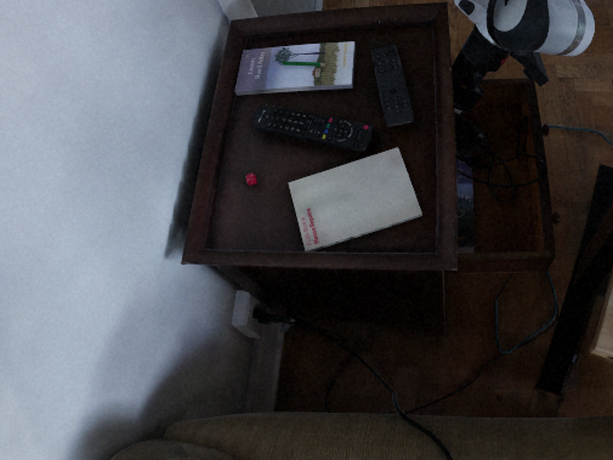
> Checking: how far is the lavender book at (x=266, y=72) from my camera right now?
99.1 cm
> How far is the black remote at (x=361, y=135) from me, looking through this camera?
88.2 cm
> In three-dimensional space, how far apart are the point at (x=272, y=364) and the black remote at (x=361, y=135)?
75.0 cm
